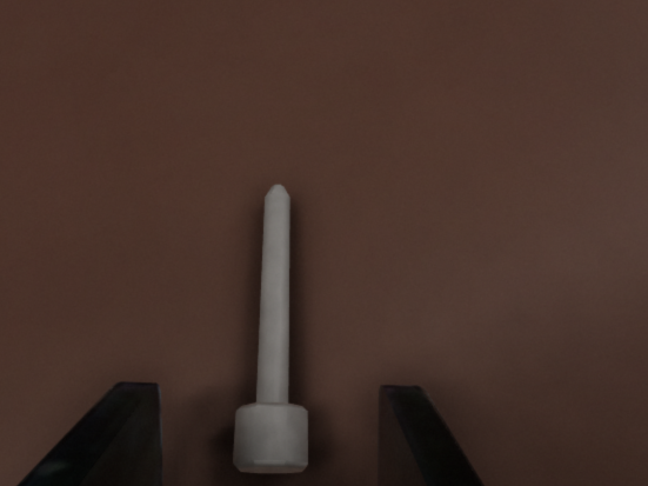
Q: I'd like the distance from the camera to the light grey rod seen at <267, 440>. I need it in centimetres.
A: 8 cm
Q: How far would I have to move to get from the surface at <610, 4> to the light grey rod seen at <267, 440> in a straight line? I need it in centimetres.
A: 17 cm
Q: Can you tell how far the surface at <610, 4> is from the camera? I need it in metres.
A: 0.16 m
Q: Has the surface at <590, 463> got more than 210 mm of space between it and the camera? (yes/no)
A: no
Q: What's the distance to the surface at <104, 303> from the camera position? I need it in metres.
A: 0.10 m
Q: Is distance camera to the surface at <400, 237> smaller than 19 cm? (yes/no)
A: yes
